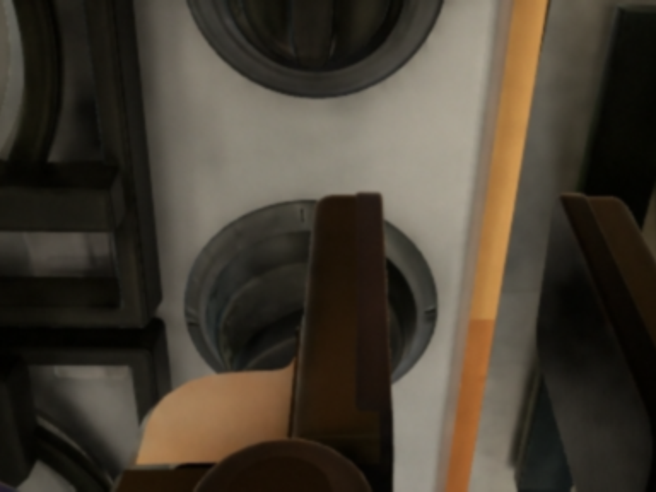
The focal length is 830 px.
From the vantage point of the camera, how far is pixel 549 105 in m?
0.793

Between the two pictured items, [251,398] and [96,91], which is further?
[96,91]

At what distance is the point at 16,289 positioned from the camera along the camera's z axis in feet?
0.622

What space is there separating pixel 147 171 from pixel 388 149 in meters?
0.052

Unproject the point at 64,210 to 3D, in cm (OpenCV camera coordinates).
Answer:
(-5.1, -0.7, 16.2)

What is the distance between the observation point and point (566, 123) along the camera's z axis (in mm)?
803

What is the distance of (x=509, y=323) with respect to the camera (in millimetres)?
933

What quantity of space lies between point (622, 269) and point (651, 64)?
0.727m

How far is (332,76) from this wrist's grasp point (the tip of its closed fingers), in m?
0.082

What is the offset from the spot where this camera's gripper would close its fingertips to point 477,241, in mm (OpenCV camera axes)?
(21, -5, 105)

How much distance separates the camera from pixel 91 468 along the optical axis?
21.1 cm

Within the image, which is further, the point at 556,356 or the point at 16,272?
the point at 16,272

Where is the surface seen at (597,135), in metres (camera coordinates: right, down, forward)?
(0.254, -0.104, 0.770)

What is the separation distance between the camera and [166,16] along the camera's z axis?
6.40 inches

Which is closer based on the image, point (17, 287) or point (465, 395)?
point (17, 287)

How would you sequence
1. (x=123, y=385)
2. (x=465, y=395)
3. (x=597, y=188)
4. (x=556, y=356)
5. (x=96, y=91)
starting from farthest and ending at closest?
(x=597, y=188)
(x=465, y=395)
(x=123, y=385)
(x=96, y=91)
(x=556, y=356)

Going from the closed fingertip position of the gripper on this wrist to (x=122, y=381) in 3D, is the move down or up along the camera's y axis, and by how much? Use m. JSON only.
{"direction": "down", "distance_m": 0.031}

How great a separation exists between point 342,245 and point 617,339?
0.026 metres

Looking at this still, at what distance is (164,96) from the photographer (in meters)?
0.171

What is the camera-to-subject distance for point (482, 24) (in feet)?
0.535

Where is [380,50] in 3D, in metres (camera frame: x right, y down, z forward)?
(0.010, -0.039, 0.163)

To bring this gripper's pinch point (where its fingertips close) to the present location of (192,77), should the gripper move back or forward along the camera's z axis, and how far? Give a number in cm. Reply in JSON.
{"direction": "forward", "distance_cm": 7.4}

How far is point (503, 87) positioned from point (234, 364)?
0.286 ft

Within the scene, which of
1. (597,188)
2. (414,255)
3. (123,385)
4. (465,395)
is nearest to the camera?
(414,255)

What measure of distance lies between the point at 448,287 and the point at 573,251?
0.382ft

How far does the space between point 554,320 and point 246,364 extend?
0.104 metres

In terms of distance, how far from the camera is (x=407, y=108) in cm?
17.2
